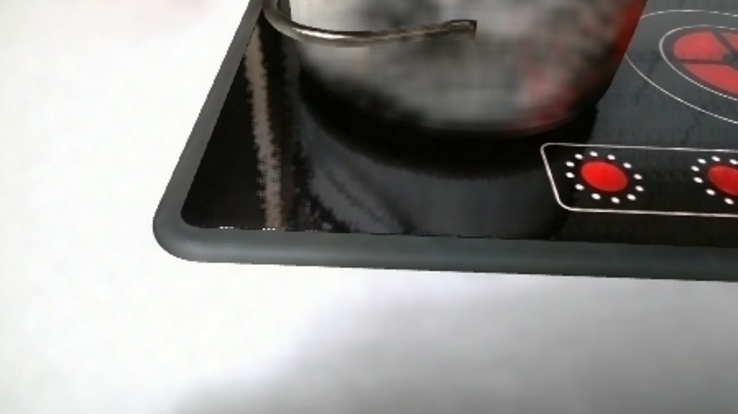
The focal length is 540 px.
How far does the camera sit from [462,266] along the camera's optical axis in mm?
130

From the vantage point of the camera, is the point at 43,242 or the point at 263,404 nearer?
the point at 263,404

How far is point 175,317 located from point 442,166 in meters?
0.080

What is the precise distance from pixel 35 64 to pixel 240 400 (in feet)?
0.501

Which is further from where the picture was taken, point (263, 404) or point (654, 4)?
point (654, 4)

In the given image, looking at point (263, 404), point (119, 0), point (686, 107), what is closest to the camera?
point (263, 404)

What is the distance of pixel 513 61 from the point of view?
0.434ft

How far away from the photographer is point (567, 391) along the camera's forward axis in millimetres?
110

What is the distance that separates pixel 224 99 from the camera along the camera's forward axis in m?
0.173

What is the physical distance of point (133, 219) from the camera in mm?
139

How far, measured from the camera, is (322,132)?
0.531ft

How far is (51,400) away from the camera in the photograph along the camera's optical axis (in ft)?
0.348

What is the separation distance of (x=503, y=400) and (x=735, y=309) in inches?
2.46

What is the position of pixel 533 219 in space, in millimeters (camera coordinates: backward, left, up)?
(-139, -43, -3)

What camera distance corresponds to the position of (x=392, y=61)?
13.8 cm

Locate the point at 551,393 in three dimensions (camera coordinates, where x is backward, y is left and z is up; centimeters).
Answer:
(-10.9, -3.7, -3.7)

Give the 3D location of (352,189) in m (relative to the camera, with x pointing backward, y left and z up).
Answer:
(-0.145, 0.004, 0.005)

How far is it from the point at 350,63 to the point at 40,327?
0.097 metres

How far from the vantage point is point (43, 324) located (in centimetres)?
11.7

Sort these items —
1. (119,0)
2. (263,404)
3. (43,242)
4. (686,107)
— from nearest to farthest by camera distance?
1. (263,404)
2. (43,242)
3. (686,107)
4. (119,0)

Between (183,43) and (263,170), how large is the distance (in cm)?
8.6

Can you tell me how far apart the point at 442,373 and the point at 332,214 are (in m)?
0.048

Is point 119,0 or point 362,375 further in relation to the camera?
point 119,0
